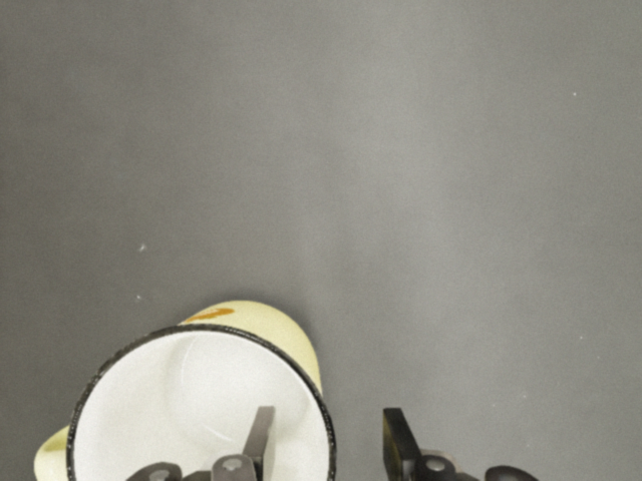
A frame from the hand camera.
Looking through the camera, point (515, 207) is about 9.2 inches away.
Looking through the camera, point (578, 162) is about 9.2 inches away.
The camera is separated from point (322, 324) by 9.2 inches.
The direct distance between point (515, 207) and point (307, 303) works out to 5.1 inches.
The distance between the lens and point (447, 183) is 9.2 inches.
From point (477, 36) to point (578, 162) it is 3.6 inches.
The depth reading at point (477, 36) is 9.1 inches.
